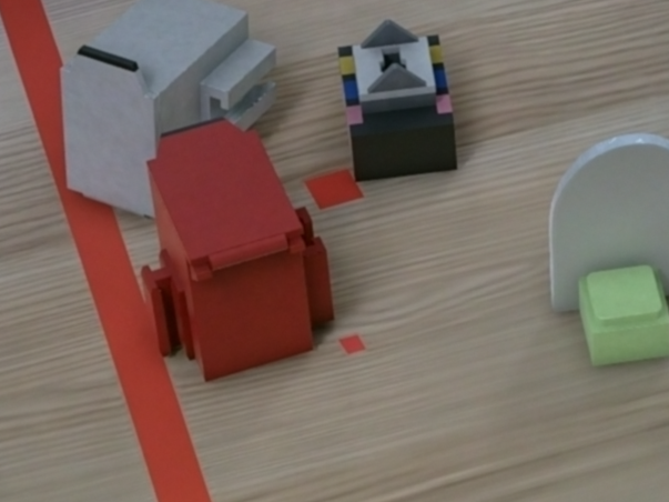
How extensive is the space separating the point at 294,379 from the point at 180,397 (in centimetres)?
4.6

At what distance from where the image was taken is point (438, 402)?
4.250 feet

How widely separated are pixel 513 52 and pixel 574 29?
0.030m

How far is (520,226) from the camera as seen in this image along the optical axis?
1.363 m

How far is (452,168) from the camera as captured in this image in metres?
1.388

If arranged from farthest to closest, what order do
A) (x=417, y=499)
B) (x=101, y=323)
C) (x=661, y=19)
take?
(x=661, y=19) > (x=101, y=323) > (x=417, y=499)

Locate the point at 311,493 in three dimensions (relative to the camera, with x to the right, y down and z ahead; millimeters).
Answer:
(-9, 94, 1267)

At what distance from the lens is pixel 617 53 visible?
4.707ft

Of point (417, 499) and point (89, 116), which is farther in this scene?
point (89, 116)

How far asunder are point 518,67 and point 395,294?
0.482 feet

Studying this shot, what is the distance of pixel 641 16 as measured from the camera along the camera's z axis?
4.761ft

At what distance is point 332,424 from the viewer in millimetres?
1292

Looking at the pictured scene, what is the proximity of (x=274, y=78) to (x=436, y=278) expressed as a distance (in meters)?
0.147

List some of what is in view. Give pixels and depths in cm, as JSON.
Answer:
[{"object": "red container", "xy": [265, 290], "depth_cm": 128.8}, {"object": "block", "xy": [411, 89], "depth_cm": 137.2}, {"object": "white plaque", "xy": [593, 224], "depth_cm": 129.0}]

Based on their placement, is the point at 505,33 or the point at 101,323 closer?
the point at 101,323

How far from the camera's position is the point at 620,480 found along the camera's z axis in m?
1.259

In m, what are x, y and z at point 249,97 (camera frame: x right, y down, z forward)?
(-0.037, -0.066, 1.403)

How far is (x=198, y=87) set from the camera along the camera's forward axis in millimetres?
1371
